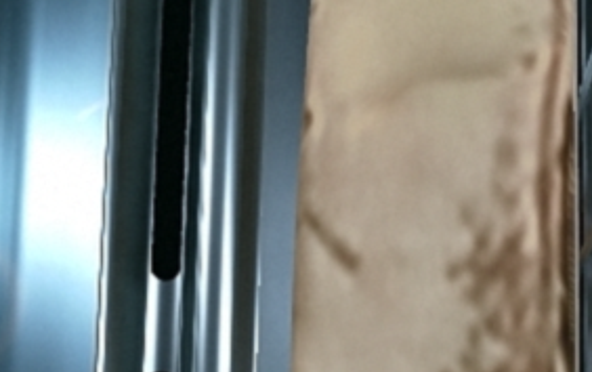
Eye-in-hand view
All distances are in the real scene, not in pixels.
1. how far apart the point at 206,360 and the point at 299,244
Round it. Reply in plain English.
Around 3 cm, point to point.
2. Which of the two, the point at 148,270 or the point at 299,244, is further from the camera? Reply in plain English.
The point at 148,270 is further.
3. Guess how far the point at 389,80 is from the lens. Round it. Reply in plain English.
Its depth is about 11 cm.
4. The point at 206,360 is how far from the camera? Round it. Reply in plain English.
That's 14 cm.
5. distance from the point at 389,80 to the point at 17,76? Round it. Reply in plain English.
Around 5 cm, point to point.
